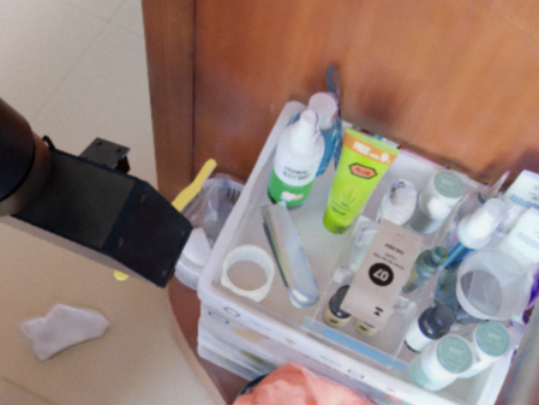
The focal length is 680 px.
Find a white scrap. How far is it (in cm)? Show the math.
Location: (64, 323)
Endpoints: (32, 342), (94, 314)
Span in pixels = sqrt((94 - 32)**2 + (342 - 314)**2) = 68 px
Actual span ~ 8.9 cm
Depth = focal length * actual span / span in pixels = 680 * 8.9 / 68 = 89.0 cm
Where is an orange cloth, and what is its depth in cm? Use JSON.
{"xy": [297, 400], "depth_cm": 65.3}
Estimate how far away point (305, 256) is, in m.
0.614
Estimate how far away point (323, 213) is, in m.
0.660
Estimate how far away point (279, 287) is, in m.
0.621
